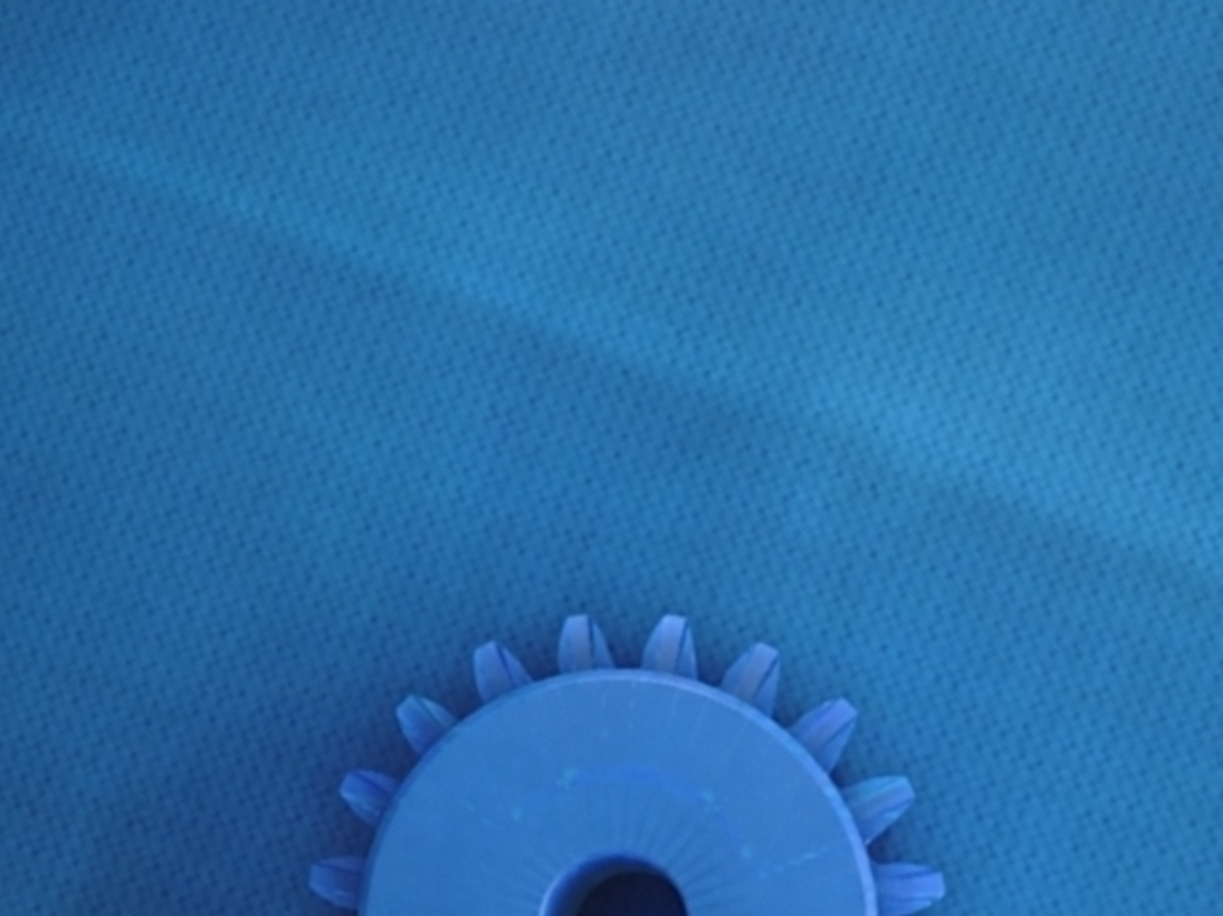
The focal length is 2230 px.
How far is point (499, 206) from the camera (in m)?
0.28
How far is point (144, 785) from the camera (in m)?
0.27
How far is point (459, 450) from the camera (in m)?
0.27
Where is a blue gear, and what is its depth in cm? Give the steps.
Location: (585, 738)
Edges: (311, 864), (917, 864)
Size in the image = 917 - 311 = 606 px
Actual size ≈ 6.2 cm
Depth = focal length × actual size / size in the image = 2230 × 6.2 / 606 = 22.8 cm
